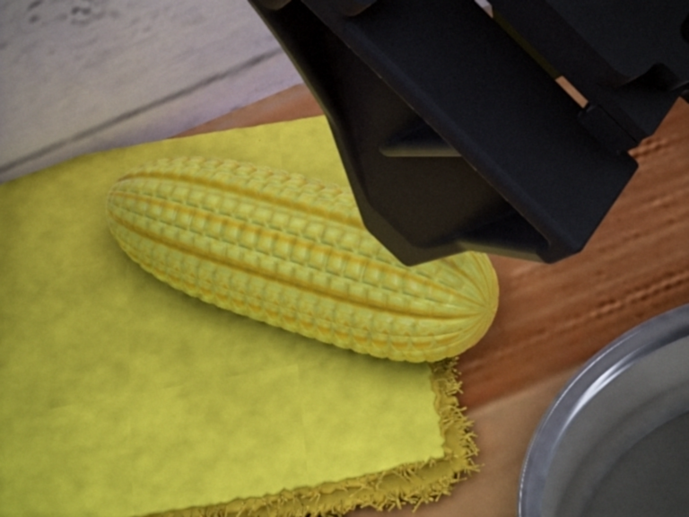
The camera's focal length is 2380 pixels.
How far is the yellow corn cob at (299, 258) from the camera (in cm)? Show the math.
True size ~ 3.3 cm
Endpoints: (277, 326), (325, 182)
Size in pixels = sqrt((325 - 277)**2 + (326 - 182)**2) = 152 px
Distance from the camera = focal length * true size / size in pixels = 2380 * 3.3 / 152 = 51.7 cm
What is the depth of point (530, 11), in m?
0.352
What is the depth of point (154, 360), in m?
0.526
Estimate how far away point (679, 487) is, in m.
0.487
